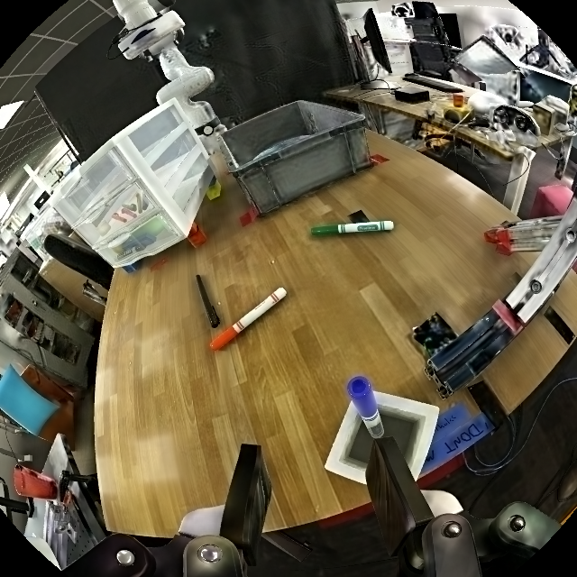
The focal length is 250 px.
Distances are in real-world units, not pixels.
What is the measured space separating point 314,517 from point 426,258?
363mm

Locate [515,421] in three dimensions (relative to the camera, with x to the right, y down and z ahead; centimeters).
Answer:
(89.9, 52.8, 59.5)

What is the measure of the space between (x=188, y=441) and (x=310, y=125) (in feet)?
2.792

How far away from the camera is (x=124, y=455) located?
11.43 inches

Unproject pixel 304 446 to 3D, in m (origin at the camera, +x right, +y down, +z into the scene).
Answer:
(0.018, 0.177, 0.240)

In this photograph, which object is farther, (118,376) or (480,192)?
(118,376)

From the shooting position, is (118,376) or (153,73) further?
(153,73)

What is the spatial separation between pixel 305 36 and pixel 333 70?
0.970ft

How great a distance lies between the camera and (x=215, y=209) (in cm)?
61.1

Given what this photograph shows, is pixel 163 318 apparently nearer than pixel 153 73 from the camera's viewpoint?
Yes

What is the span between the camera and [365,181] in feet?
1.546

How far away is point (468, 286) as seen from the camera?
275 mm

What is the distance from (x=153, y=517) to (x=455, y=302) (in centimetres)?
52.5

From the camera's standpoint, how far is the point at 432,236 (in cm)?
34.0

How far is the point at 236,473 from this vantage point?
57 millimetres

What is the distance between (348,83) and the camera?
1.201 m

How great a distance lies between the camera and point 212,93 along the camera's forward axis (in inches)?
39.68
